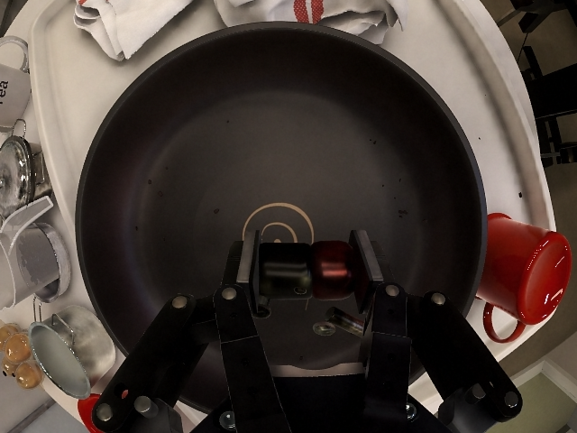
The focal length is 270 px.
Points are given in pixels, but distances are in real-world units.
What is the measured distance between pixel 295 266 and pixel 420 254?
14.6 centimetres

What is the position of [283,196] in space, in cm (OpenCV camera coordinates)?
(-0.4, -1.6, 21.0)

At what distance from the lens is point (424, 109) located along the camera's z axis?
0.160 meters

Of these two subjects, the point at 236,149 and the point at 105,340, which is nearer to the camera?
the point at 236,149

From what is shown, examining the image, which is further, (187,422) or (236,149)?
(187,422)

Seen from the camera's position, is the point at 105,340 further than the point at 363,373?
Yes

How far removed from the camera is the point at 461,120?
20.1cm

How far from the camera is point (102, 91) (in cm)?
20.5

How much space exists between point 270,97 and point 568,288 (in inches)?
77.23

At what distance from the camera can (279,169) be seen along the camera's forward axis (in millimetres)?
207

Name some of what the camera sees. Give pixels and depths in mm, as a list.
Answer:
- red mug (540, 283): 136 mm
- round metal container (48, 297): 224 mm
- round metal cookware (29, 187): 181 mm
- small steel pot (68, 360): 227 mm

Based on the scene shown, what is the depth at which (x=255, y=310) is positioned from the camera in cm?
11.1

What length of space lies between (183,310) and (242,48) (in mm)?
169

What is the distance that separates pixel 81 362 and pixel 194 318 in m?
0.223

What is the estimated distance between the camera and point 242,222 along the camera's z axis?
0.699ft

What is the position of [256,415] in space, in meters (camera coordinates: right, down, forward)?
(-0.008, 0.048, 0.052)

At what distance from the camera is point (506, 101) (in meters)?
0.181

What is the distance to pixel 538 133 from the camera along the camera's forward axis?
618mm
